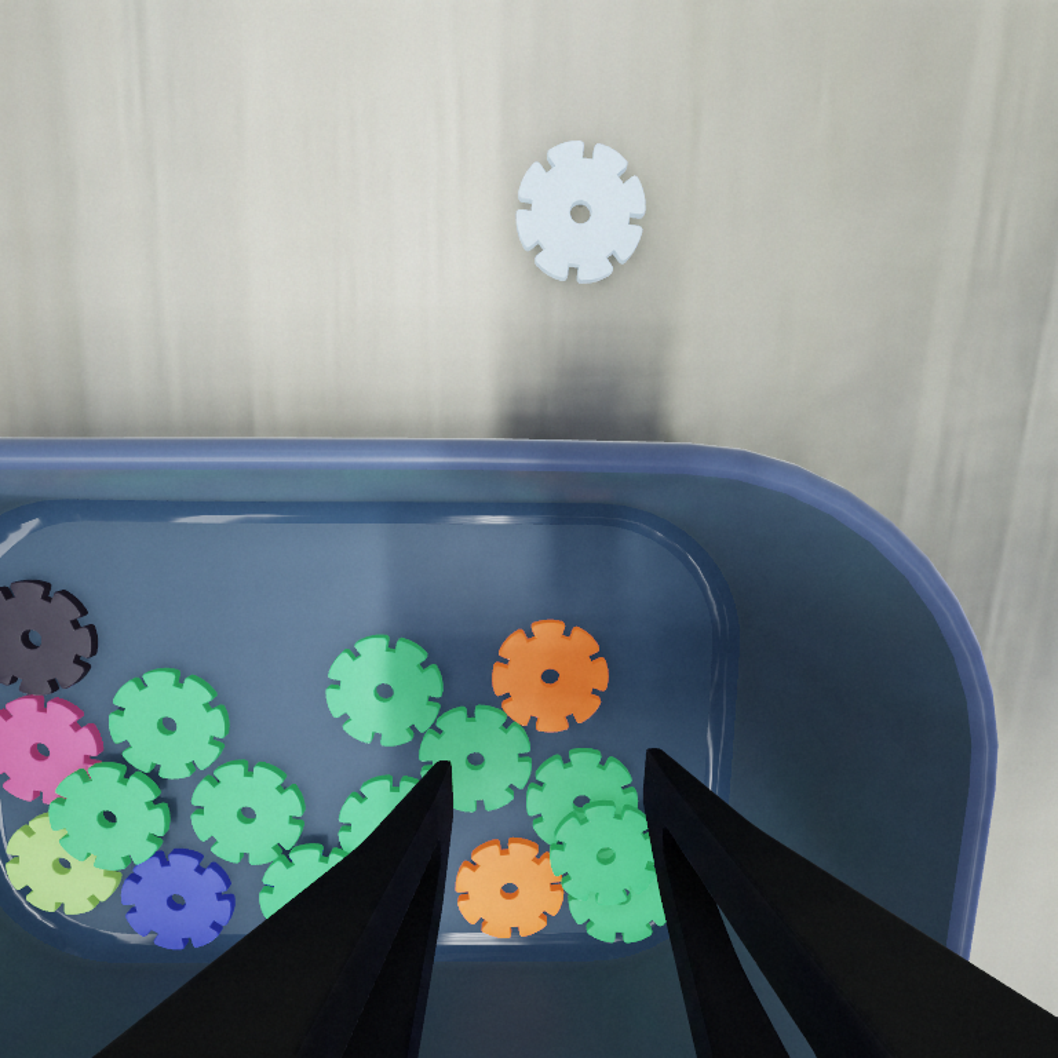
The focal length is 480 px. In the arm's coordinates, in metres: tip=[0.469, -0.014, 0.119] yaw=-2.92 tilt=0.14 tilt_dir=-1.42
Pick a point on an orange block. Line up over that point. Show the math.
Orange block: pixel (573, 660)
Going straight down, the gripper lands at: (542, 705)
Error right in the image: about 0.008 m
Error up in the image: about 0.014 m
Image right, in the arm's axes = (cos(yaw), sin(yaw)) = (cos(-2.92), sin(-2.92)) = (-0.976, -0.220)
Image up, in the arm's axes = (-sin(yaw), cos(yaw)) = (0.220, -0.976)
Move = error right * image right + error up * image up = 0.008 * (-0.976, -0.220) + 0.014 * (0.220, -0.976) = (-0.005, -0.015) m
New position = tip + move = (0.469, -0.014) + (-0.005, -0.015) = (0.464, -0.029) m
Length of the move = sqrt((-0.005)^2 + (-0.015)^2) = 0.016 m
Lined up before the move (within 0.02 m)? 0.016 < 0.02, so yes
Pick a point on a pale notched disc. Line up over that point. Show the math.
Pale notched disc: pixel (613, 197)
Going straight down, the gripper lands at: (542, 705)
Error right in the image: about 0.017 m
Error up in the image: about 0.135 m
Image right, in the arm's axes = (cos(yaw), sin(yaw)) = (cos(-2.92), sin(-2.92)) = (-0.976, -0.220)
Image up, in the arm's axes = (-sin(yaw), cos(yaw)) = (0.220, -0.976)
Move = error right * image right + error up * image up = 0.017 * (-0.976, -0.220) + 0.135 * (0.220, -0.976) = (0.013, -0.136) m
New position = tip + move = (0.469, -0.014) + (0.013, -0.136) = (0.482, -0.150) m
Length of the move = sqrt(0.013^2 + (-0.136)^2) = 0.137 m
Lined up before the move (within 0.02 m)? 0.137 >= 0.02, so no
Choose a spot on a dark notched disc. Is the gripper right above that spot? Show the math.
Dark notched disc: pixel (15, 641)
Going straight down, the gripper lands at: (542, 705)
Error right in the image: about -0.146 m
Error up in the image: about 0.020 m
Image right, in the arm's axes = (cos(yaw), sin(yaw)) = (cos(-2.92), sin(-2.92)) = (-0.976, -0.220)
Image up, in the arm's axes = (-sin(yaw), cos(yaw)) = (0.220, -0.976)
Move = error right * image right + error up * image up = -0.146 * (-0.976, -0.220) + 0.020 * (0.220, -0.976) = (0.147, 0.013) m
New position = tip + move = (0.469, -0.014) + (0.147, 0.013) = (0.616, -0.001) m
Length of the move = sqrt(0.147^2 + 0.013^2) = 0.148 m
Lined up (within 0.02 m)? 0.148 >= 0.02, so no
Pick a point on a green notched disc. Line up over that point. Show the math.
Green notched disc: pixel (84, 830)
Going straight down, the gripper lands at: (542, 705)
Error right in the image: about -0.132 m
Error up in the image: about -0.037 m
Image right, in the arm's axes = (cos(yaw), sin(yaw)) = (cos(-2.92), sin(-2.92)) = (-0.976, -0.220)
Image up, in the arm's axes = (-sin(yaw), cos(yaw)) = (0.220, -0.976)
Move = error right * image right + error up * image up = -0.132 * (-0.976, -0.220) + (-0.037) * (0.220, -0.976) = (0.121, 0.065) m
New position = tip + move = (0.469, -0.014) + (0.121, 0.065) = (0.590, 0.051) m
Length of the move = sqrt(0.121^2 + 0.065^2) = 0.137 m
Lined up before the move (within 0.02 m)? 0.137 >= 0.02, so no
